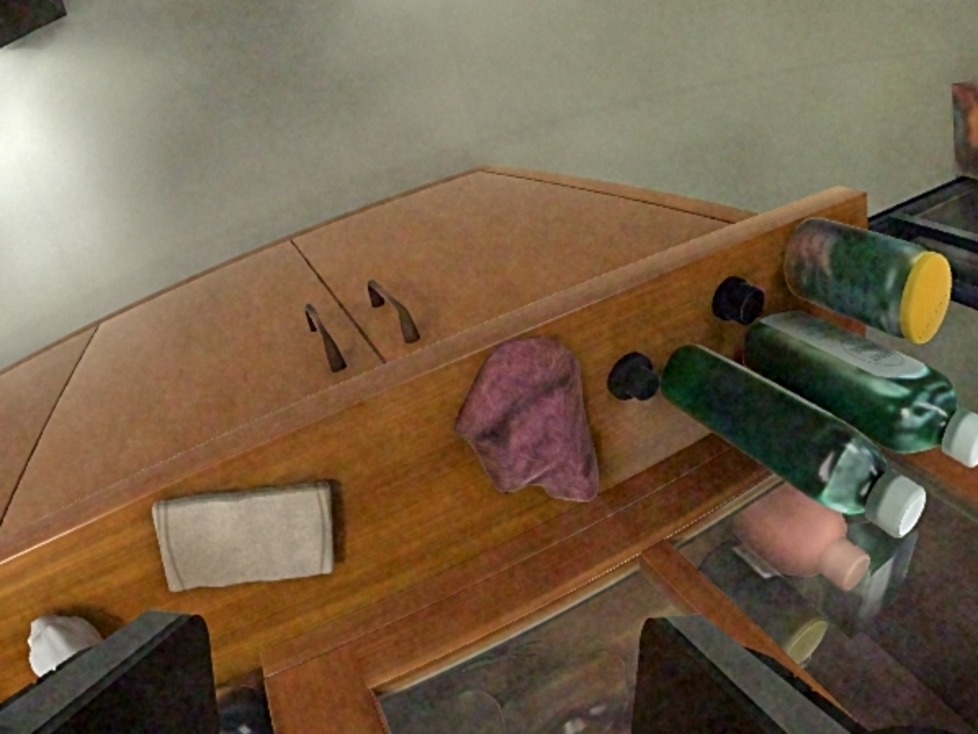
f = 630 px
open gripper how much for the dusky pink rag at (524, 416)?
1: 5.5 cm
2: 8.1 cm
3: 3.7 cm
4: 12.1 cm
2
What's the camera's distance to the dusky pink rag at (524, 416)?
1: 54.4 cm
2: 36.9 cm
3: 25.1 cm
2
